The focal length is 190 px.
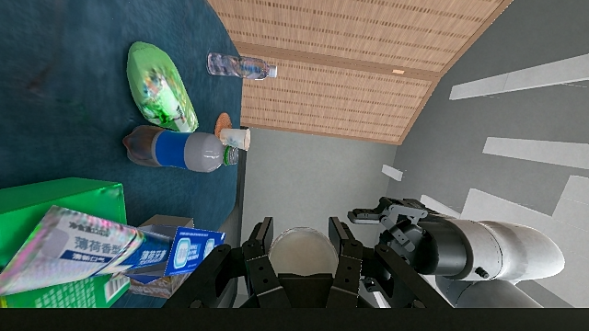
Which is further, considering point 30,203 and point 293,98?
point 293,98

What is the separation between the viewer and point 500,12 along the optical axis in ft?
2.408

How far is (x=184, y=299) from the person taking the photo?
0.091 meters

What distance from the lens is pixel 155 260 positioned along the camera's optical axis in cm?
23.3

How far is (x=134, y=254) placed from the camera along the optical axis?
0.659 feet

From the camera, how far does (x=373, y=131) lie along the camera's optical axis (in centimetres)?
125.2

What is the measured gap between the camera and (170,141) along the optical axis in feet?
0.880

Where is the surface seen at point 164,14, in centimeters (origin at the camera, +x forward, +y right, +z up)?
(31.8, -21.8, 25.3)

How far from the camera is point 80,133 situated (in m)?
0.215

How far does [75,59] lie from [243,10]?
0.797 metres

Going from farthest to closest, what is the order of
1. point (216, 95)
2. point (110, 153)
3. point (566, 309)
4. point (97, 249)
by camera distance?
point (216, 95), point (110, 153), point (97, 249), point (566, 309)

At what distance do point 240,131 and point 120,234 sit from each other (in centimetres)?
45.6

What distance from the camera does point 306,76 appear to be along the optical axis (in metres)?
1.025

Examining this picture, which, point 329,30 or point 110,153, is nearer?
point 110,153

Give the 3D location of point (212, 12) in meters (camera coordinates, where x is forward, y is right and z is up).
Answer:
(0.474, -0.205, 0.382)

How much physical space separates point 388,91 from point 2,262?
1282 mm

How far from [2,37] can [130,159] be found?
157 millimetres
